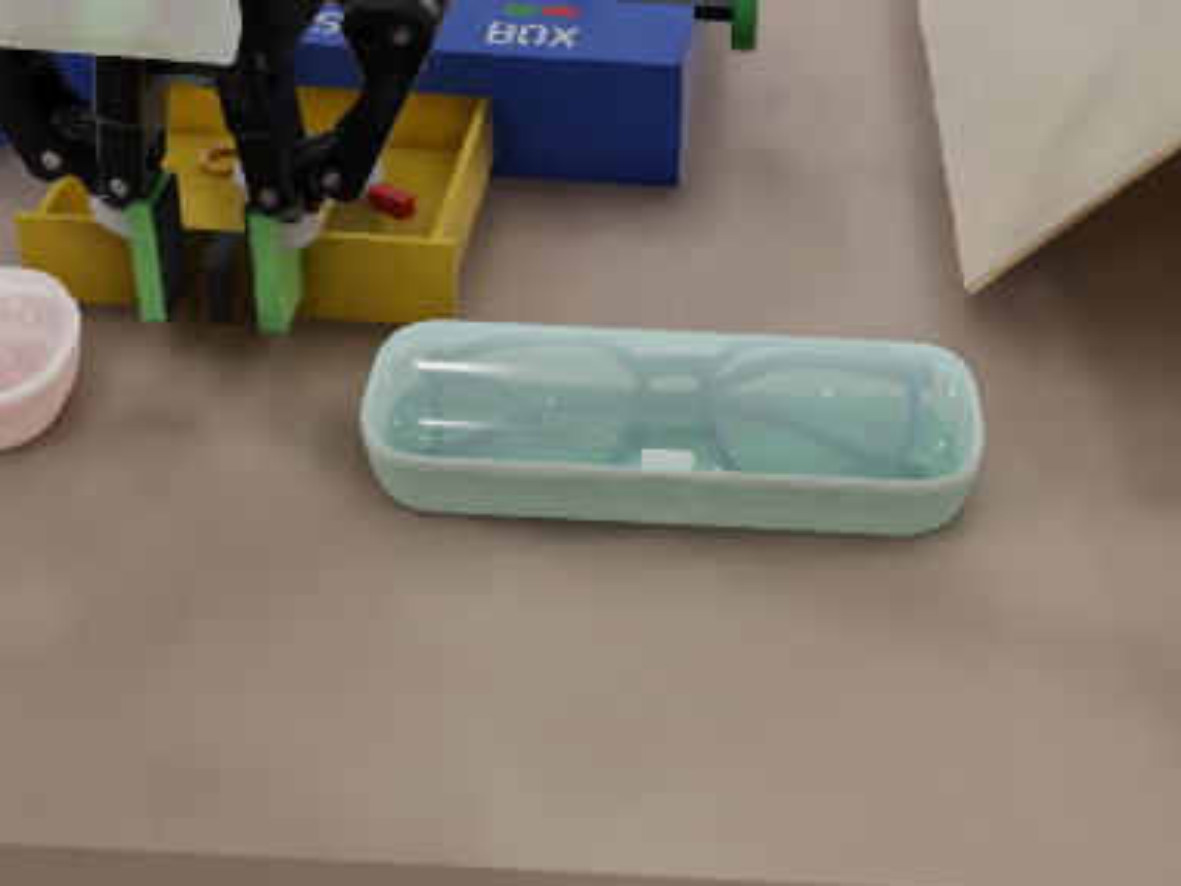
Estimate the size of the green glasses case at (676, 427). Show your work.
Actual size: about 15.9 cm
Edges: (359, 412), (981, 442)
Apparent size = sqrt((981 - 359)^2 + (442 - 412)^2) = 623 px
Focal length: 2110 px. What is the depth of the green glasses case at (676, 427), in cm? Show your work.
Depth = focal length * actual size / apparent size = 2110 * 15.9 / 623 = 53.9 cm
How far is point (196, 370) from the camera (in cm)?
60.5
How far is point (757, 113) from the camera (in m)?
0.738
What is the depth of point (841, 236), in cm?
67.2
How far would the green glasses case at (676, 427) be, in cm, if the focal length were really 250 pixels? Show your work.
Depth = focal length * actual size / apparent size = 250 * 15.9 / 623 = 6.4 cm
